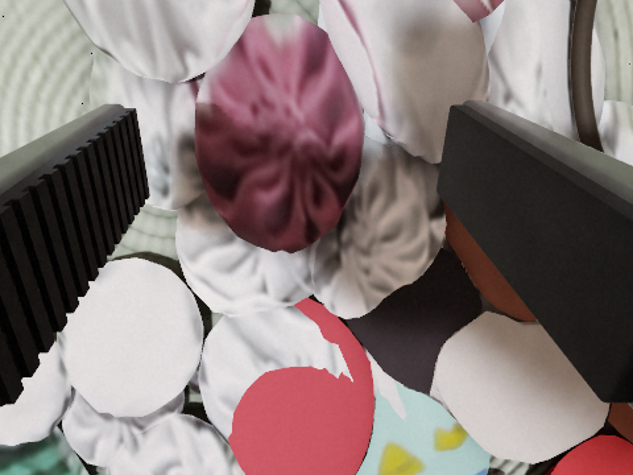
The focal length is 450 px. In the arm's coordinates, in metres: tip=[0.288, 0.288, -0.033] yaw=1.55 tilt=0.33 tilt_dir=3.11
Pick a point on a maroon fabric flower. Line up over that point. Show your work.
Maroon fabric flower: pixel (296, 132)
Spot straight below the gripper: (290, 144)
Gap right in the picture ≈ 0.001 m
Gap up in the picture ≈ 0.004 m
Picture right, in the arm's axes = (cos(yaw), sin(yaw)) = (cos(1.55), sin(1.55)) = (0.021, 1.000)
Picture up, in the arm's axes = (-sin(yaw), cos(yaw)) = (-1.000, 0.021)
Move = gap right × picture right + gap up × picture up = 0.001 × (0.021, 1.000) + 0.004 × (-1.000, 0.021) = (-0.004, 0.001) m
New position = tip + move = (0.288, 0.288) + (-0.004, 0.001) = (0.284, 0.289) m
Length of the move = √((-0.004)² + 0.001²) = 0.004 m
Lined up already (within 0.02 m)? 0.004 < 0.02, so yes
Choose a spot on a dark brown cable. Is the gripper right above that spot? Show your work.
Dark brown cable: pixel (582, 99)
Spot straight below the gripper: (290, 144)
Gap right in the picture ≈ 0.089 m
Gap up in the picture ≈ 0.013 m
Picture right, in the arm's axes = (cos(yaw), sin(yaw)) = (cos(1.55), sin(1.55)) = (0.021, 1.000)
Picture up, in the arm's axes = (-sin(yaw), cos(yaw)) = (-1.000, 0.021)
Move = gap right × picture right + gap up × picture up = 0.089 × (0.021, 1.000) + 0.013 × (-1.000, 0.021) = (-0.011, 0.089) m
New position = tip + move = (0.288, 0.288) + (-0.011, 0.089) = (0.277, 0.377) m
Length of the move = √((-0.011)² + 0.089²) = 0.090 m
Lined up (within 0.02 m)? 0.090 ≥ 0.02, so no
